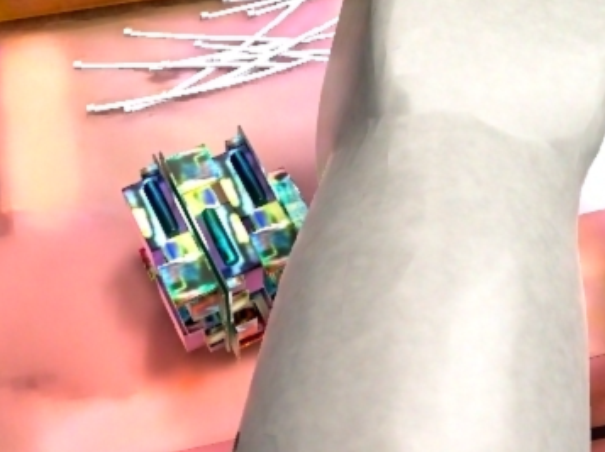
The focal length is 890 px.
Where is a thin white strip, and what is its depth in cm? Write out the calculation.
Location: (139, 100)
Endpoints: (86, 111), (298, 65)
Size in the image = √((298 − 86)² + (111 − 65)²) = 217 px
Physical size ≈ 14.8 cm
Distance from the camera = focal length × physical size / size in the image = 890 × 14.8 / 217 = 60.7 cm
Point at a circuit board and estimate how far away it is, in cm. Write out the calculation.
Location: (187, 285)
Endpoints: (139, 181), (206, 316)
Size in the image = √((206 − 139)² + (316 − 181)²) = 151 px
Physical size ≈ 8.1 cm
Distance from the camera = focal length × physical size / size in the image = 890 × 8.1 / 151 = 47.7 cm
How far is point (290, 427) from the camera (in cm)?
23.7
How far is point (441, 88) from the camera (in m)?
0.28
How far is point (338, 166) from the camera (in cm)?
29.1
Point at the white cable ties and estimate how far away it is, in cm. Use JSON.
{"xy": [239, 53], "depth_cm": 62.2}
